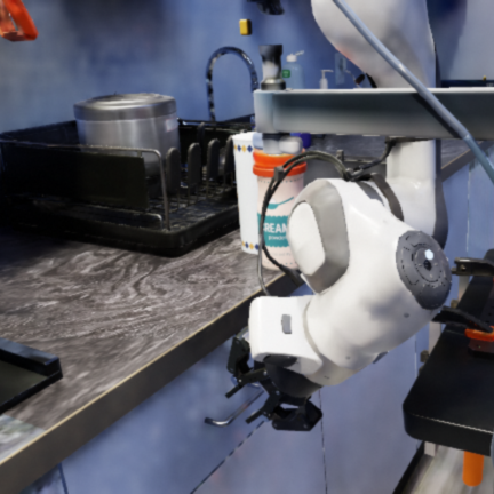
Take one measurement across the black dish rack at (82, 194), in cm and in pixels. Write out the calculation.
Actual size ≈ 41.9 cm
Edge pixels: (5, 207), (233, 182)
Apparent size = √((233 - 5)² + (207 - 182)²) = 229 px
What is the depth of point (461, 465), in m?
1.745
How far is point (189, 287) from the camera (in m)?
0.834
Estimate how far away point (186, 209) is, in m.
1.147
